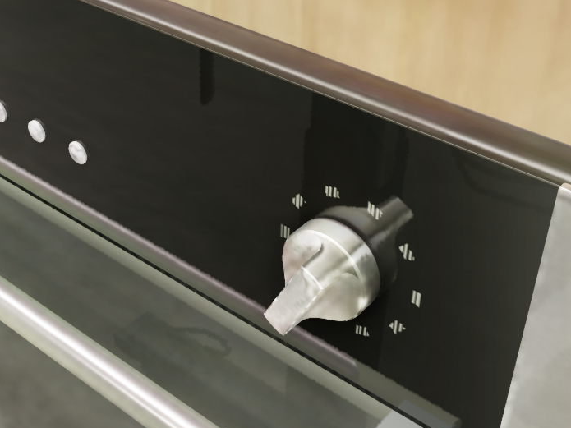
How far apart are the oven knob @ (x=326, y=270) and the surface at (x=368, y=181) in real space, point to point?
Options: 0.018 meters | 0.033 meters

0.033 meters

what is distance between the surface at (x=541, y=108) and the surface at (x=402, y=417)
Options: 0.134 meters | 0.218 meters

0.134 meters

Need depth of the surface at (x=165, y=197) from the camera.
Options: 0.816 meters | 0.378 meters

0.378 meters

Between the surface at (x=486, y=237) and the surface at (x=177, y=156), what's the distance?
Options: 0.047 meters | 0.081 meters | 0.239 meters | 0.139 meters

0.139 meters

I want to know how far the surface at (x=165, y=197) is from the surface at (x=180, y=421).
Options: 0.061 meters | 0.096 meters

0.096 meters

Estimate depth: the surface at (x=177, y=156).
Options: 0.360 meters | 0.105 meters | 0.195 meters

0.360 meters

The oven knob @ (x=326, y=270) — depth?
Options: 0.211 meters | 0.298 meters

0.298 meters

